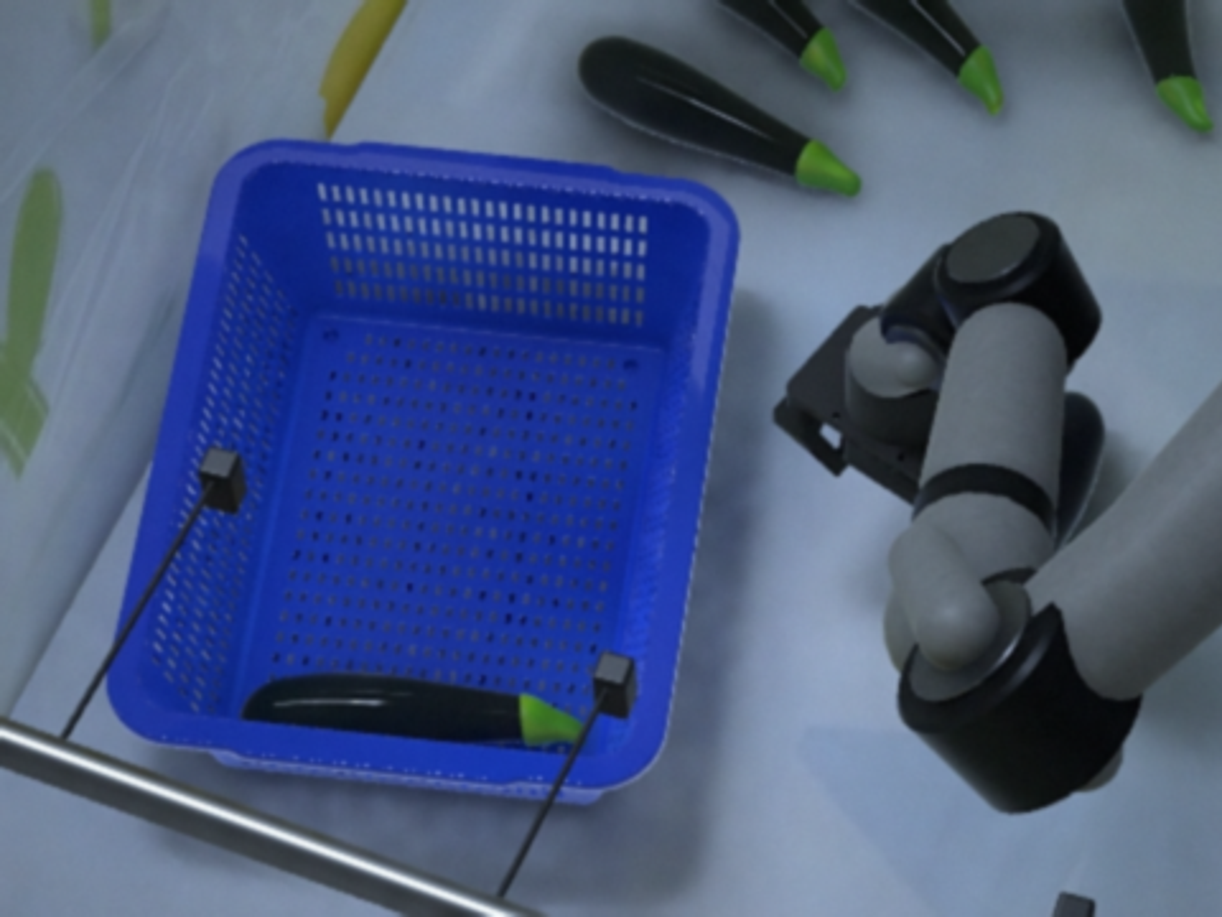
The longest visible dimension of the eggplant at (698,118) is 0.2 metres.
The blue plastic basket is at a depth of 2.5 metres.
